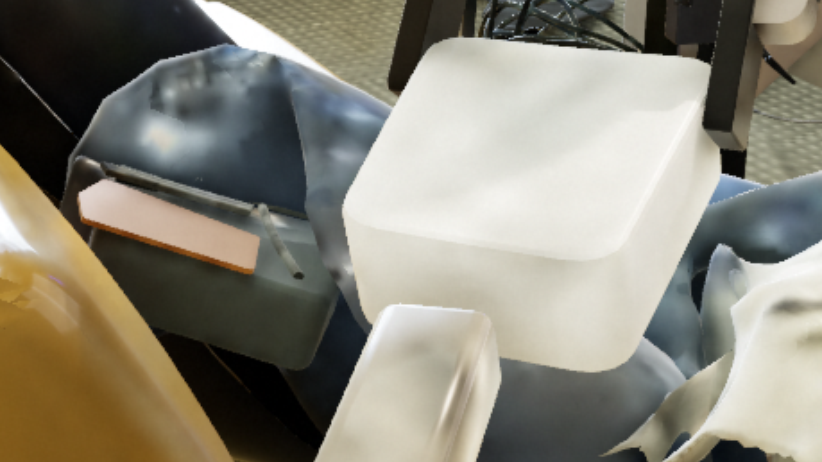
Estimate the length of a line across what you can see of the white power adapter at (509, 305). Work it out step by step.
Actual span ~ 6.5 cm
Opposite edges: (345, 225), (624, 362)
Span in pixels = sqrt((624 - 345)**2 + (362 - 225)**2) = 311 px
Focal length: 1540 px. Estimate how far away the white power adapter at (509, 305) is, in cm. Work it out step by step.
Distance from the camera = focal length * actual span / span in pixels = 1540 * 6.5 / 311 = 32.2 cm
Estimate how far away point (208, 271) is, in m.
0.550
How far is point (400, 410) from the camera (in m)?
0.277
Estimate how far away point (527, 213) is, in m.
0.319
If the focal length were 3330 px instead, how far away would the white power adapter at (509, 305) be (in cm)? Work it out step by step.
Distance from the camera = focal length * actual span / span in pixels = 3330 * 6.5 / 311 = 69.6 cm
